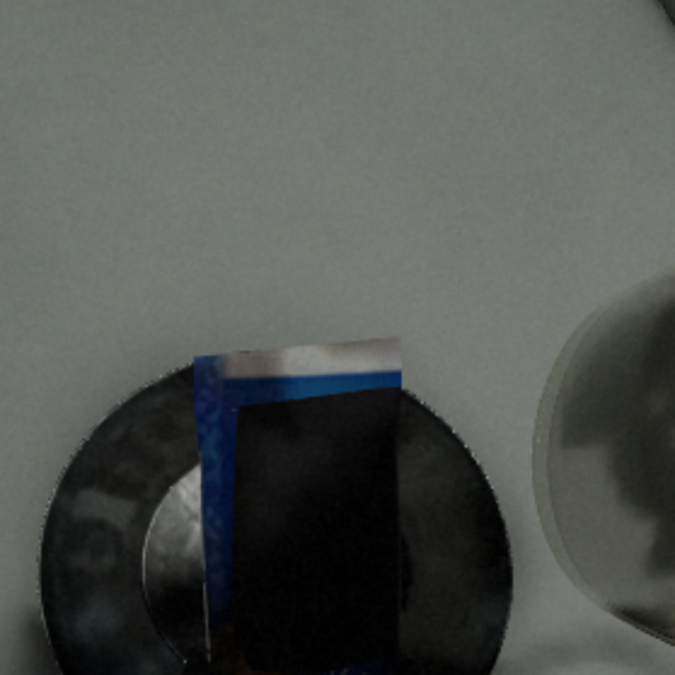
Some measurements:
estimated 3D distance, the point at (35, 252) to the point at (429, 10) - 17.5 cm.
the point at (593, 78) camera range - 23.4 cm.
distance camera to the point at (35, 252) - 20.4 cm.
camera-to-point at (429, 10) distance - 23.3 cm.
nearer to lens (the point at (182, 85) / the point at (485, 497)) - The point at (485, 497).
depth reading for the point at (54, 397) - 19.7 cm.
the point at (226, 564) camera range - 14.0 cm.
